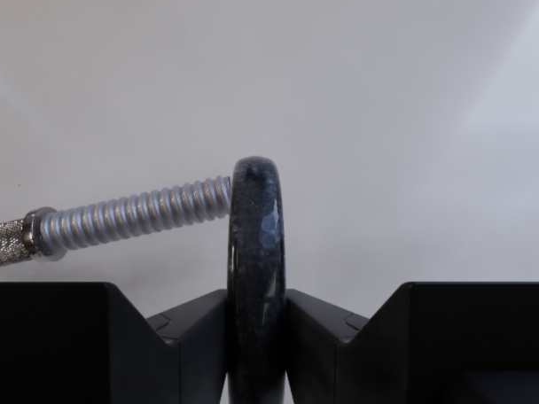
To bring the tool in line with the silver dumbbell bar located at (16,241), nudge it left.
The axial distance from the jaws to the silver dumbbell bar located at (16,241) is 3.4 inches.
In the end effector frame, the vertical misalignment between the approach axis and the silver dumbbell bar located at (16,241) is 0.1 inches up.
